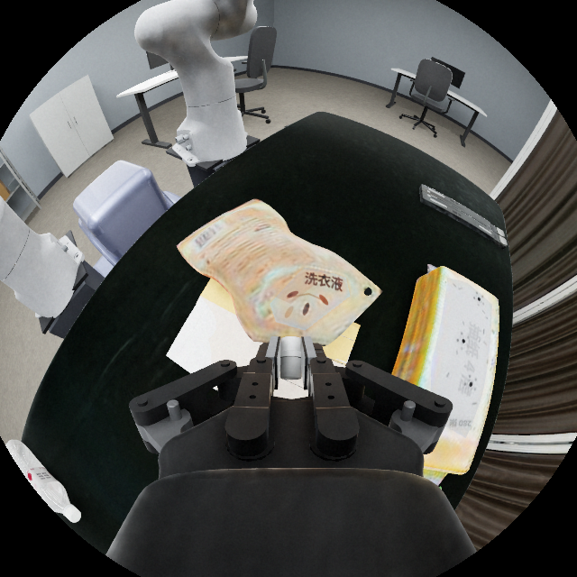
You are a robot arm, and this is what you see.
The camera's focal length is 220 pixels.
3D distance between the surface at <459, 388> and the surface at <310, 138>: 24.2 inches.
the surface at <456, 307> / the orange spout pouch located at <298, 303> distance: 8.7 inches.
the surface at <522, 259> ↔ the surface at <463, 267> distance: 26.0 inches.
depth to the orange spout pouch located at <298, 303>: 6.5 inches.
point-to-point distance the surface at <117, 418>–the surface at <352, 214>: 19.8 inches.
